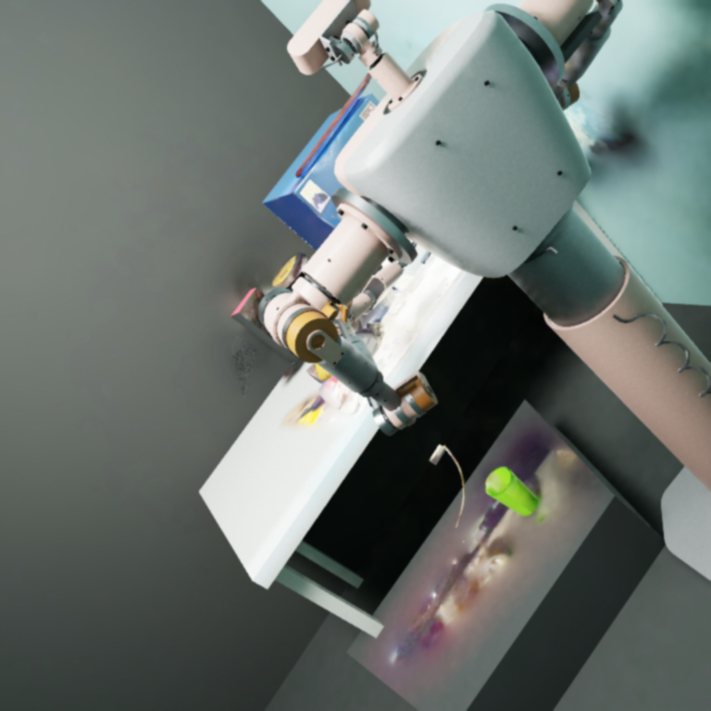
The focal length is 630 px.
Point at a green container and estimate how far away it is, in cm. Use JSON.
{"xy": [520, 504], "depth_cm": 168.0}
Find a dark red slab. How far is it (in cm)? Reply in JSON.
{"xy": [305, 166], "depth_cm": 174.7}
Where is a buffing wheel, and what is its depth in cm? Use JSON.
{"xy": [286, 272], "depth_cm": 188.7}
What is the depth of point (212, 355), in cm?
216.8
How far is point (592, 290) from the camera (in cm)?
109.5
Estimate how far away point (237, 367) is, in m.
2.210
